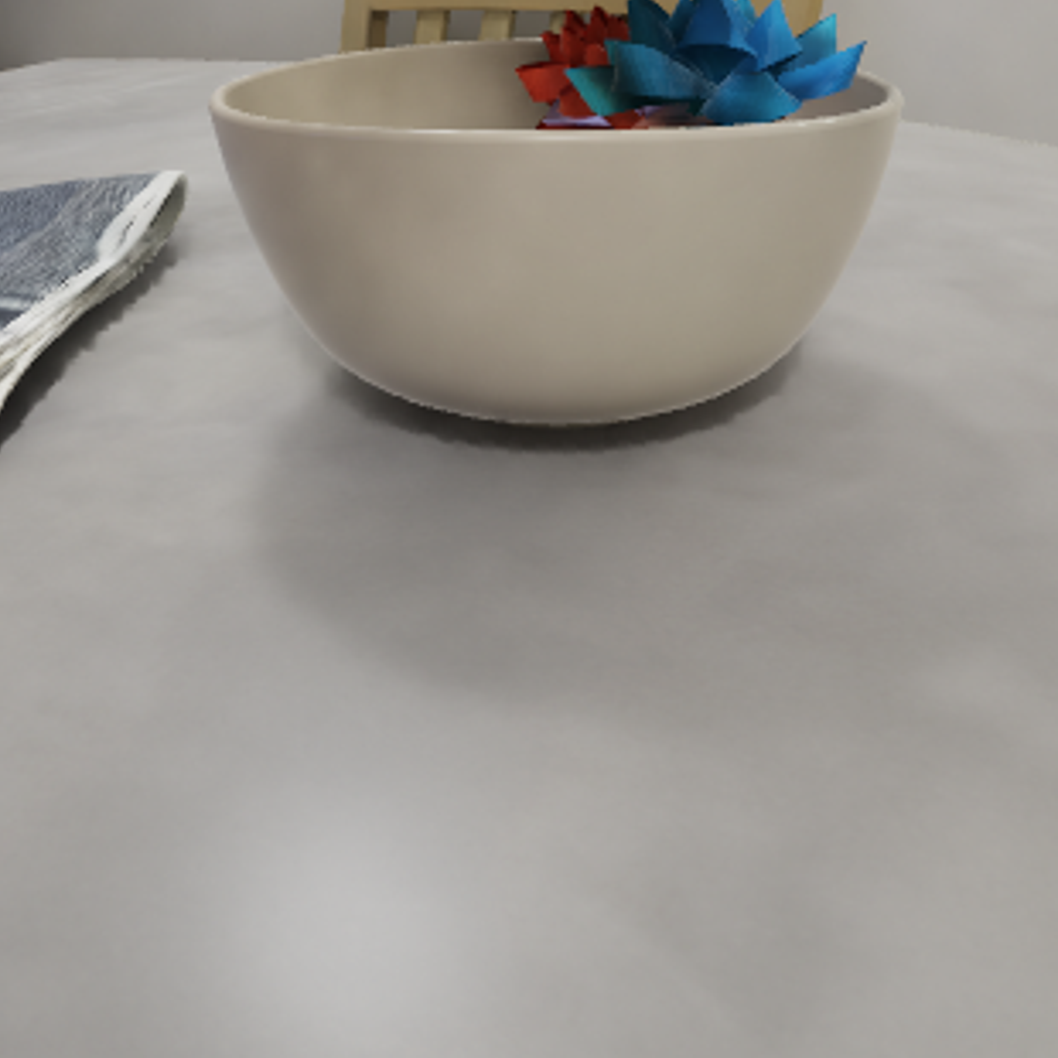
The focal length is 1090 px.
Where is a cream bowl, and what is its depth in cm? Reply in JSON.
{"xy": [390, 223], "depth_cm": 18.2}
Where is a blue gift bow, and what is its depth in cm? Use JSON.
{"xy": [732, 56], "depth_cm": 20.9}
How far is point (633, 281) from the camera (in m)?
0.182
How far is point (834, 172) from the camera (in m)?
0.186
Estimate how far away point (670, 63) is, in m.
0.205
